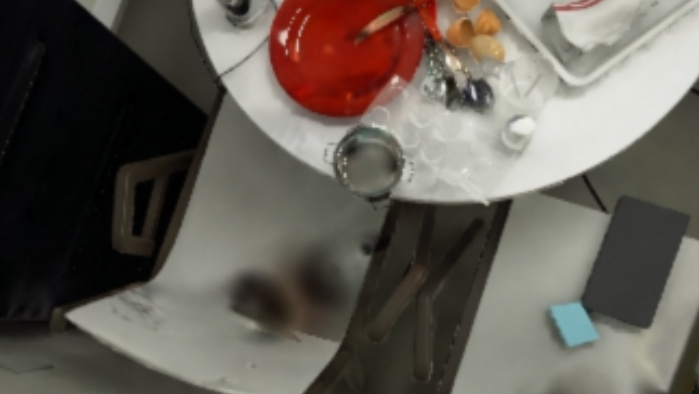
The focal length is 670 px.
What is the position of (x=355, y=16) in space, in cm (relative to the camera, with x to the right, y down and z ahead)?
(1.0, -30.0, 111.7)

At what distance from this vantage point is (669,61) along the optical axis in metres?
1.04

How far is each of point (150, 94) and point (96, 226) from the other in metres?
0.33

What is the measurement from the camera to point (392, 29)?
3.621 feet

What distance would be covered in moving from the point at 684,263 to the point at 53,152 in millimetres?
1202

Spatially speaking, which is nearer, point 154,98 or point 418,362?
point 418,362

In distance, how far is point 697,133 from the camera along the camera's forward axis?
1.73 meters

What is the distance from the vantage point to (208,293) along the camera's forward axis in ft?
4.38

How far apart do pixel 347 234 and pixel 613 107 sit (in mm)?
551

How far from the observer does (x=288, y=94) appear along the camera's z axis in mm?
1089

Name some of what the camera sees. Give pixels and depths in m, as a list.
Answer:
- red plate [325, 50]: 1.113 m
- clear plastic egg carton [468, 165]: 1.036 m
- chair [236, 295]: 1.336 m

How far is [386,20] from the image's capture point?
1.09m

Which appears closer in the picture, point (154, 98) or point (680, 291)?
point (680, 291)

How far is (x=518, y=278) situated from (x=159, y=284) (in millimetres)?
708

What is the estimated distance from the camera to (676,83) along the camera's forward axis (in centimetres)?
103.4

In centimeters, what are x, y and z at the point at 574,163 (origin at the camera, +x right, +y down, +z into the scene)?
(34.5, -5.1, 103.3)

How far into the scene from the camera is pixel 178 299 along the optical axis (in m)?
1.31
